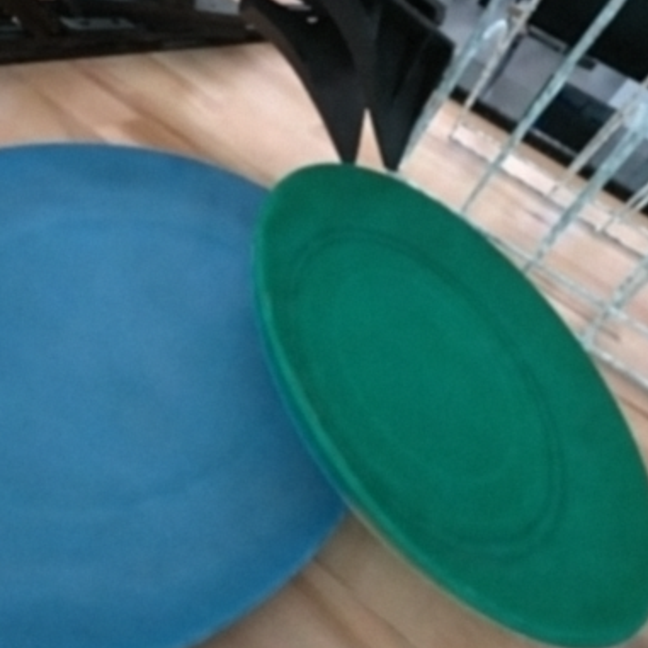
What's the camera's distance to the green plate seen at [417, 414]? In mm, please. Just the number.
200
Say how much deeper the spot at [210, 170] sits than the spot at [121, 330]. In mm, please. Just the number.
71
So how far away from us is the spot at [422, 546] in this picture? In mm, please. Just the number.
151
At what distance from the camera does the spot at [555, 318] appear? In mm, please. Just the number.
290
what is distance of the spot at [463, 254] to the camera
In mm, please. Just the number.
303
